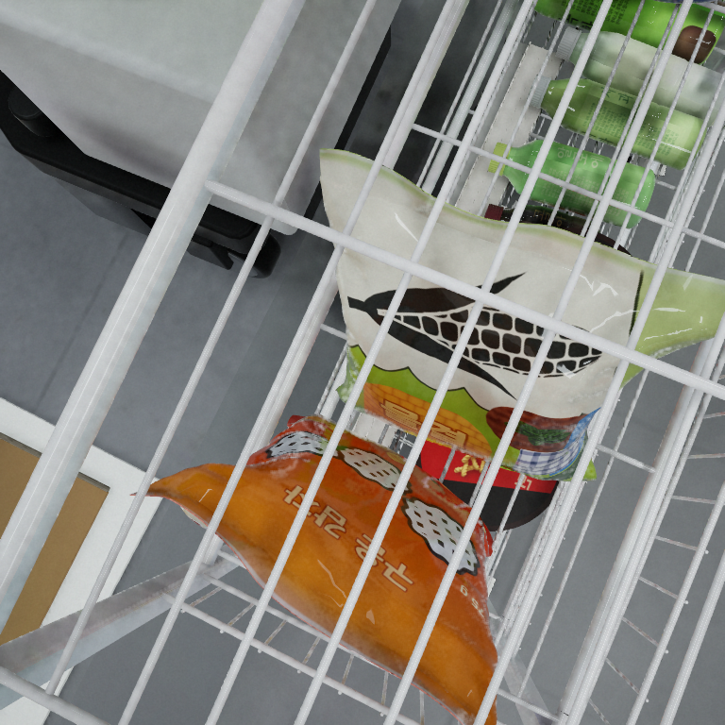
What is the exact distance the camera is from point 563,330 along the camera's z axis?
21.6cm

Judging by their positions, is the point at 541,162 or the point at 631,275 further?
the point at 631,275

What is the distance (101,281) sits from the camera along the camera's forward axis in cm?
119.6

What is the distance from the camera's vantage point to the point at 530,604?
8.23 inches

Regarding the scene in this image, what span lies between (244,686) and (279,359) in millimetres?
501

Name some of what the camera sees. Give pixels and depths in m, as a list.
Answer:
- white wire rack (71, 434): 0.222 m

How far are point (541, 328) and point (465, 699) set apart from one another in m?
0.15

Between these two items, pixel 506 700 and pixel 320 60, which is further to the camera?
pixel 506 700

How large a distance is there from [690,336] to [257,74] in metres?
0.20

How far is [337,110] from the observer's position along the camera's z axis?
0.84 meters

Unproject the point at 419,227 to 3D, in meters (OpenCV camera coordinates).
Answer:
(0.025, -0.059, 0.313)

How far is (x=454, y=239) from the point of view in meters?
0.31

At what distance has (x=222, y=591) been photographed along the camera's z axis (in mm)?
1107

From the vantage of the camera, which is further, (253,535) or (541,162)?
(253,535)

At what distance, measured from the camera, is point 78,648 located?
0.949 feet

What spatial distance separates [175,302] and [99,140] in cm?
39.7

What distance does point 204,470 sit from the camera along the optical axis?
0.31 meters

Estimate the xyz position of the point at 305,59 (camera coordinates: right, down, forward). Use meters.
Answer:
(-0.053, -0.283, 0.671)
